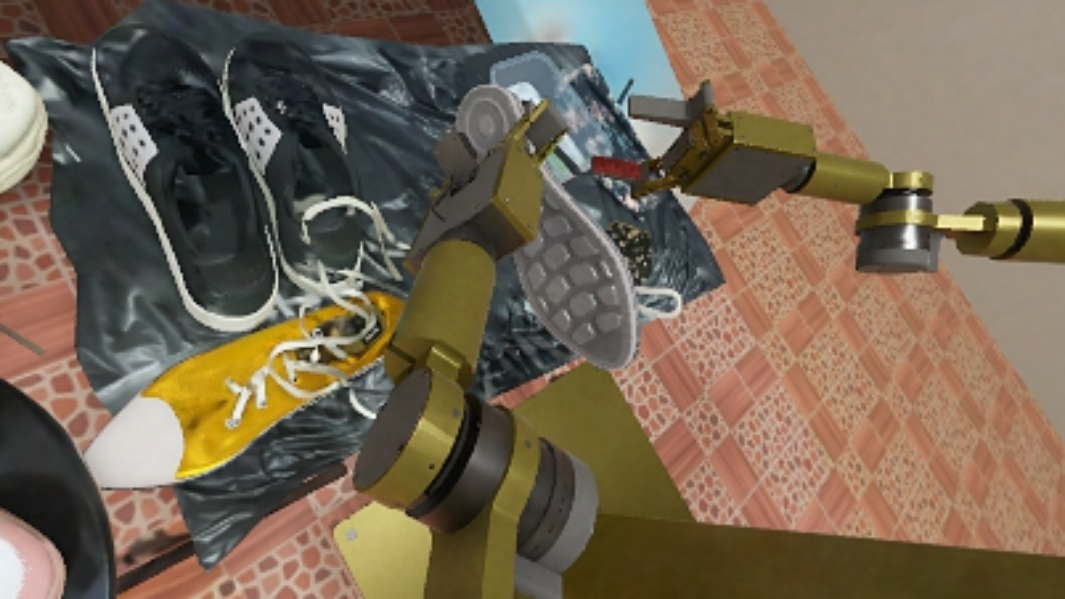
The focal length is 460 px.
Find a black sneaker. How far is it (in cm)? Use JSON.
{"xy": [178, 109], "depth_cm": 42.5}
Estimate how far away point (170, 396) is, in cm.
39.2
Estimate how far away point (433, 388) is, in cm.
19.5
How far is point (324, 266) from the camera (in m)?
0.455
